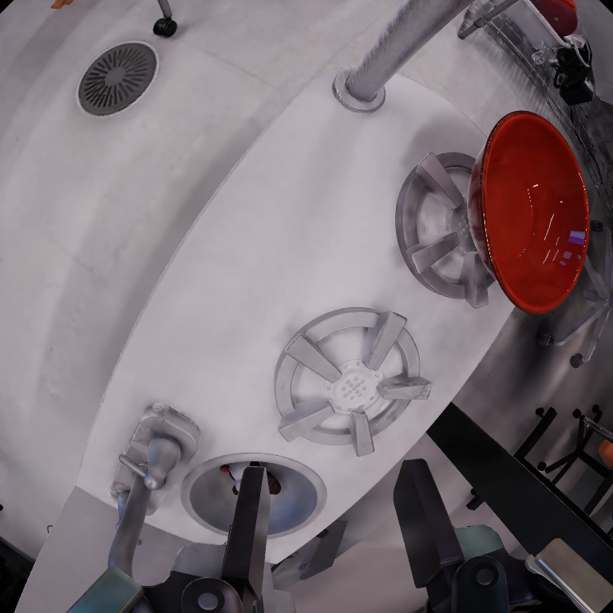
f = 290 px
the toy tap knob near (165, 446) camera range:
19.9 centimetres.
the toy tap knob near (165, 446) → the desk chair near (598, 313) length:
134.1 centimetres.
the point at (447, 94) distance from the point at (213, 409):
91.9 centimetres.
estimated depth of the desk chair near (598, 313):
72.0 centimetres.
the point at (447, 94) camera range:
60.7 centimetres.
